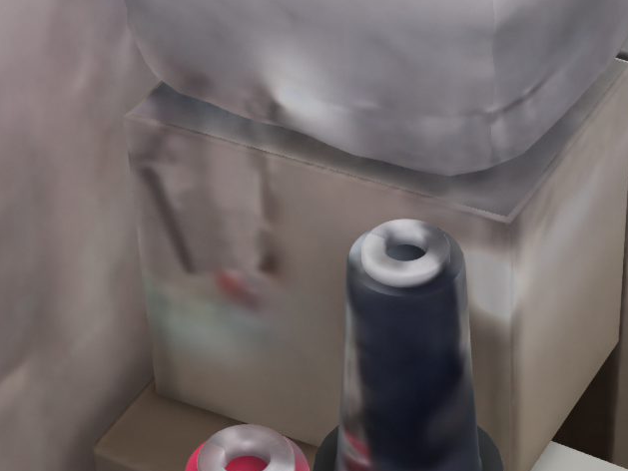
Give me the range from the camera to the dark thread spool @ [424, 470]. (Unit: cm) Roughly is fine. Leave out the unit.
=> 87
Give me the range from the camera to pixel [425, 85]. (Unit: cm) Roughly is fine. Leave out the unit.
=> 88
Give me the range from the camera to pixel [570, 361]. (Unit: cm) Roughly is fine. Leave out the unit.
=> 105
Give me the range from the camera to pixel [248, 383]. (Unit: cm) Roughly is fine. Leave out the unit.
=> 106
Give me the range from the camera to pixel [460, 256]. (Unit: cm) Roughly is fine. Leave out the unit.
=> 83
